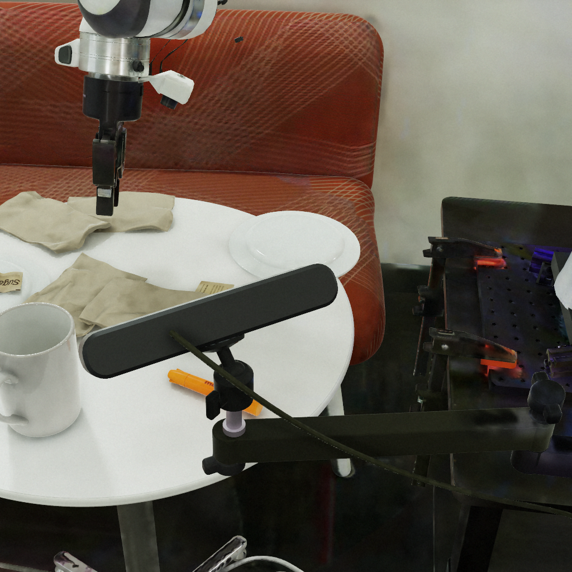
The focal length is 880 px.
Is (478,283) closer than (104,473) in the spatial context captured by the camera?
No

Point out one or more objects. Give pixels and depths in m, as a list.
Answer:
- brown sugar packet (12, 285): 1.141 m
- white mug (44, 343): 0.976 m
- beige napkin (35, 223): 1.293 m

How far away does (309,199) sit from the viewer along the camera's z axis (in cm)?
190.2

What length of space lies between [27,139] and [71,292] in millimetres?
948

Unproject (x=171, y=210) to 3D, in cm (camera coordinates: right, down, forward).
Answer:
(-17.4, -11.4, 132.9)

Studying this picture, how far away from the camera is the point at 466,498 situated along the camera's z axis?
90.0 centimetres

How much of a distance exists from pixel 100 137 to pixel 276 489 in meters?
1.002

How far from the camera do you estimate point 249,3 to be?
1982mm

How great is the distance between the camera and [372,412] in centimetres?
205.0

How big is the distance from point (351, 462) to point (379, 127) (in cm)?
80.6

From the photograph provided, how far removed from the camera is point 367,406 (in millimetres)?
2066

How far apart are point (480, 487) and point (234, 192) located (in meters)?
1.127

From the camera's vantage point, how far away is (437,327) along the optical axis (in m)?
2.306

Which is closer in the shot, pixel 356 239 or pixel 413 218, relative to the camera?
pixel 356 239

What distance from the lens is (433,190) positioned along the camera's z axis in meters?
2.232

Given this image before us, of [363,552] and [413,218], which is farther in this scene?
[413,218]

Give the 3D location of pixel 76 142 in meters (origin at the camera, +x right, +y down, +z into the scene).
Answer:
(-0.475, -0.324, 1.988)

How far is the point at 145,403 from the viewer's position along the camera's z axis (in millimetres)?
1003
